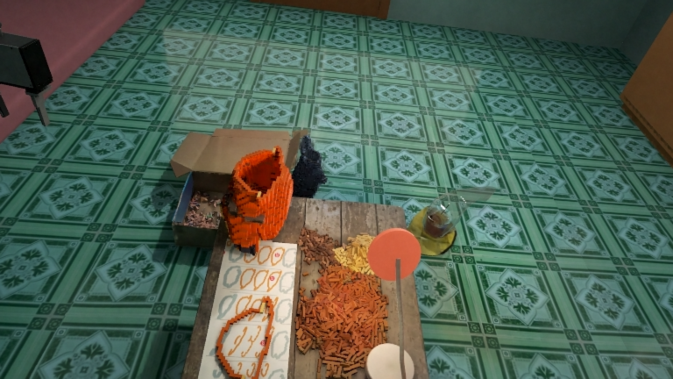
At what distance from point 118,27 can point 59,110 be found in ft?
2.802

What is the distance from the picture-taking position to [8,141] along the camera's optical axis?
5.665 ft

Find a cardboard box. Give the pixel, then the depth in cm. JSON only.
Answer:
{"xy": [201, 161], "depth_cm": 162.0}

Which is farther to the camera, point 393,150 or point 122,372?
point 393,150

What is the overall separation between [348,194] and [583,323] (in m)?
0.911

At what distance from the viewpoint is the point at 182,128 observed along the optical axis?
6.260 feet

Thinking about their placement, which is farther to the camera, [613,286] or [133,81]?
[133,81]

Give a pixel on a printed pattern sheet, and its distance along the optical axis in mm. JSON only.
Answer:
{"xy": [248, 279], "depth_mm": 1003}

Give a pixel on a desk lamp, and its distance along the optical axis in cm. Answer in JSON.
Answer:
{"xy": [399, 246], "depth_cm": 70.5}

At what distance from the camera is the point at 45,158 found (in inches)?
66.17

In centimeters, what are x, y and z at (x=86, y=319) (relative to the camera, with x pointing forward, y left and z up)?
(121.1, 69.9, -36.4)

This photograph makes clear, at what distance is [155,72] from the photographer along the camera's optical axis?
2247mm

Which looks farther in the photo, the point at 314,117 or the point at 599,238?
the point at 314,117

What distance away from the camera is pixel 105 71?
2.197 m

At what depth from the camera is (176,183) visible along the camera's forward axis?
164.9 cm

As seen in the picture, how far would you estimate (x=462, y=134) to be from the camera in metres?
2.132

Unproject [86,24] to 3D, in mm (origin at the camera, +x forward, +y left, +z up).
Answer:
(2322, 1341, 885)

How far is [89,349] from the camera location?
45.32 inches

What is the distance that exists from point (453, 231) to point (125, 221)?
1.170 m

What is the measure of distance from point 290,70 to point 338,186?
982 mm
